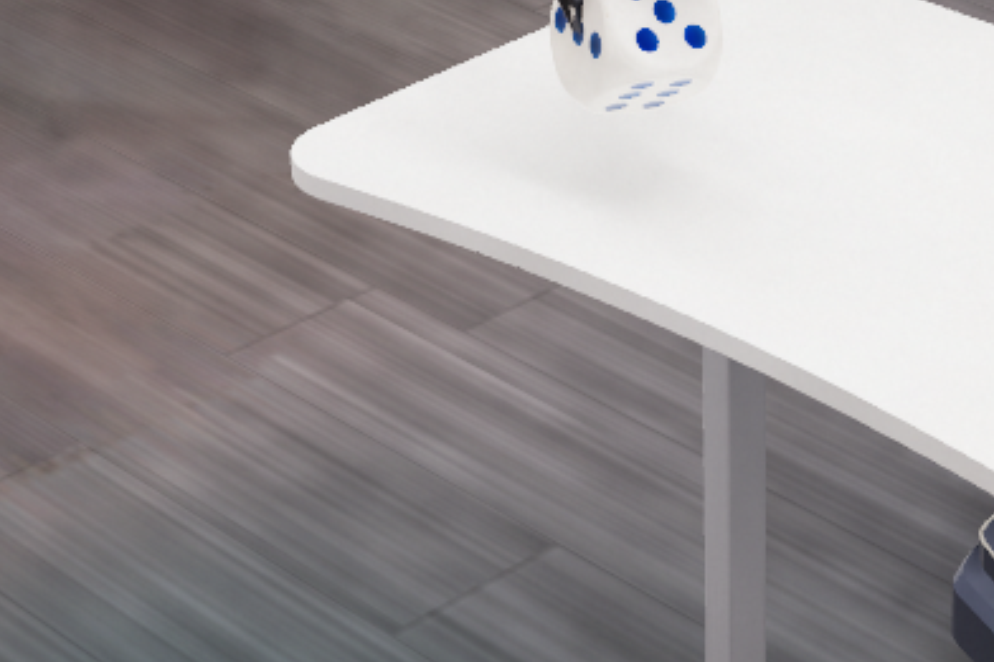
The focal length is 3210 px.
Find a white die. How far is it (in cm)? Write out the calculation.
Position in the image: (645, 19)
Edge pixels: (550, 32), (722, 32)
Size in the image = 722 - 550 = 172 px
Real size: about 10.9 cm
Depth = focal length * real size / size in the image = 3210 * 10.9 / 172 = 203.4 cm
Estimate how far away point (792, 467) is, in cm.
293.5
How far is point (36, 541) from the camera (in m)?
2.832
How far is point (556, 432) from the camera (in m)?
2.993
